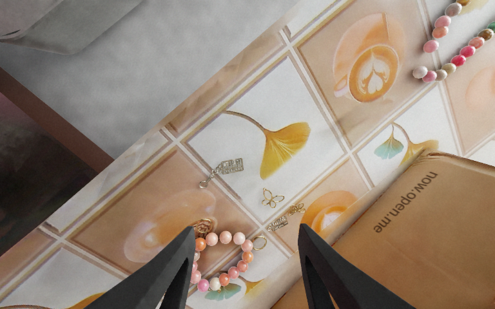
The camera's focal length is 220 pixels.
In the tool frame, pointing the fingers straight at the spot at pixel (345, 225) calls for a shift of 0.097 m right and 0.072 m down.
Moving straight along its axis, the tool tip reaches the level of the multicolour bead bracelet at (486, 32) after 0.117 m.
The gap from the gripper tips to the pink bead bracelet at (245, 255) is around 0.083 m.
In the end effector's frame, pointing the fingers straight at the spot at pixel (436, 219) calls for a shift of 0.147 m right and 0.033 m down.
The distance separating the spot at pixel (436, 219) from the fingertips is 0.158 m.
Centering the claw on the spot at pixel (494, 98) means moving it 0.240 m right and 0.042 m up.
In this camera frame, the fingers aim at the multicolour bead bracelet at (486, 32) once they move up.
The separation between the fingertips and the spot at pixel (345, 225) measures 0.146 m.
